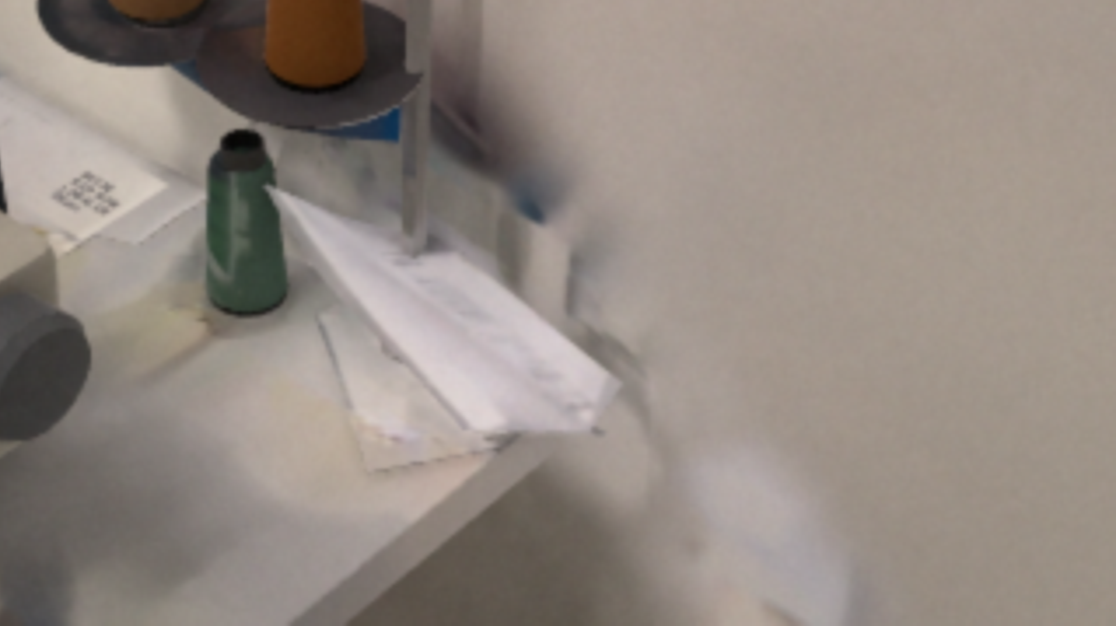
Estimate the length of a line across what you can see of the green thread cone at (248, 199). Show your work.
Physical size ≈ 12.1 cm
Edges: (248, 129), (248, 317)
Apparent size = 317 - 129 = 188 px
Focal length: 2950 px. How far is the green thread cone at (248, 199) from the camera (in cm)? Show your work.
Depth = focal length · physical size / apparent size = 2950 · 12.1 / 188 = 189.9 cm
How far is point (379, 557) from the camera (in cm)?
168.5
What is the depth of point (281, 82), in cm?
165.7
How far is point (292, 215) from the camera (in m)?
1.772
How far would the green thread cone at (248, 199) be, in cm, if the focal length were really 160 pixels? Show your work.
Depth = focal length · physical size / apparent size = 160 · 12.1 / 188 = 10.3 cm
